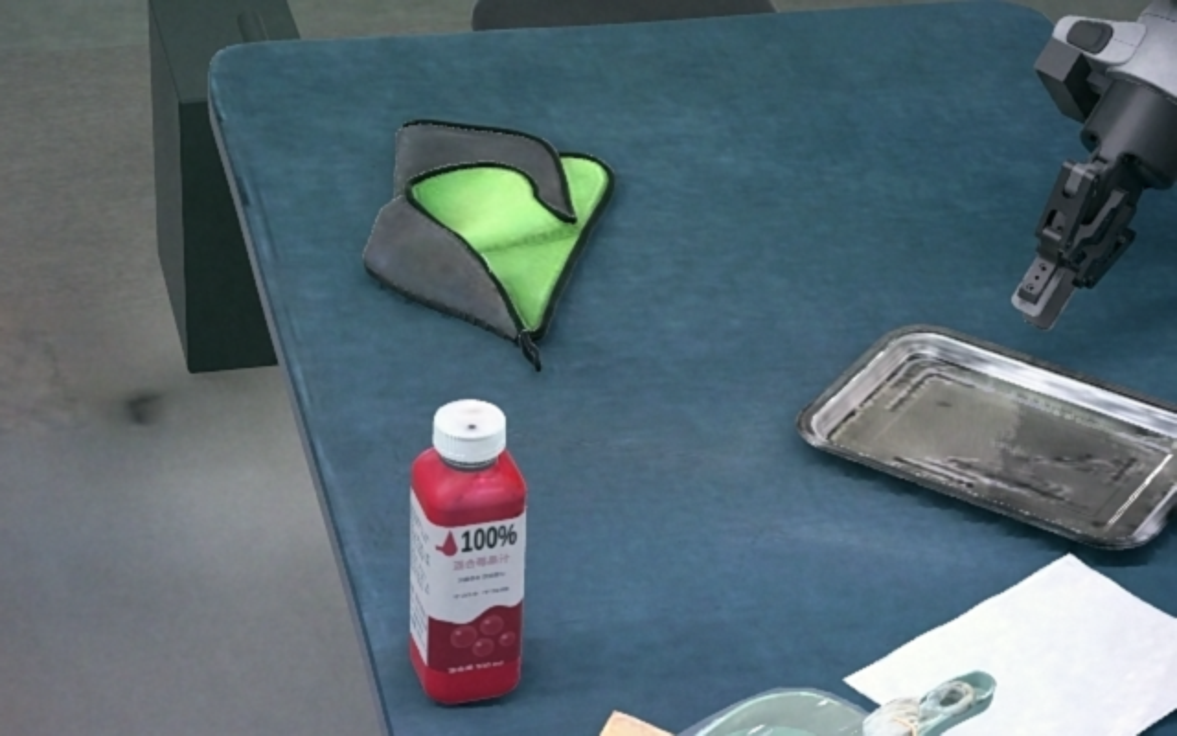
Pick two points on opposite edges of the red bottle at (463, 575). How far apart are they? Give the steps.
Actual span ≈ 7.0 cm
Endpoints: (410, 575), (524, 575)
Span in pixels = 524 − 410 = 114 px
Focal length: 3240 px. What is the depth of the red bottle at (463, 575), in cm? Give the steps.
Distance = focal length × actual span ÷ span in pixels = 3240 × 7.0 ÷ 114 = 198.9 cm
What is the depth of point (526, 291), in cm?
232.4
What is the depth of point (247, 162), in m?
2.494
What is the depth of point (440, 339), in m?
2.282
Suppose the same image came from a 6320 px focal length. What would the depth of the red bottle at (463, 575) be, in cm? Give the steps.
Distance = focal length × actual span ÷ span in pixels = 6320 × 7.0 ÷ 114 = 388.1 cm
